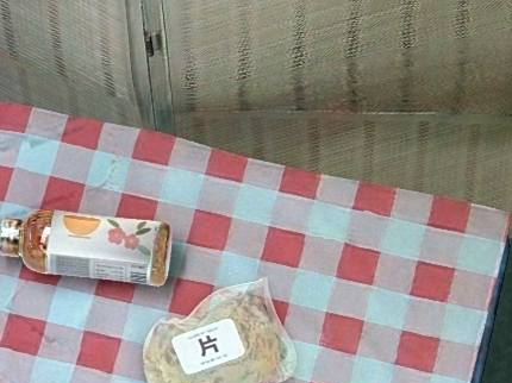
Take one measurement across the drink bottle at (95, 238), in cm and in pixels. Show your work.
Physical size ~ 6.3 cm
Edge pixels: (91, 276), (98, 215)
Apparent size = sqrt((98 - 91)**2 + (276 - 215)**2) = 61 px
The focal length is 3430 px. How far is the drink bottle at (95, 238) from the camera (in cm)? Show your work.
Distance = focal length * physical size / apparent size = 3430 * 6.3 / 61 = 354.2 cm
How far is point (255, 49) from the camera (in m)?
3.611
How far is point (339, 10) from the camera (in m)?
3.597
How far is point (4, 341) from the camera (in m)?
3.500
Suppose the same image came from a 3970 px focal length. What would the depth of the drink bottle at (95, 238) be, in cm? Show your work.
Distance = focal length * physical size / apparent size = 3970 * 6.3 / 61 = 410.0 cm
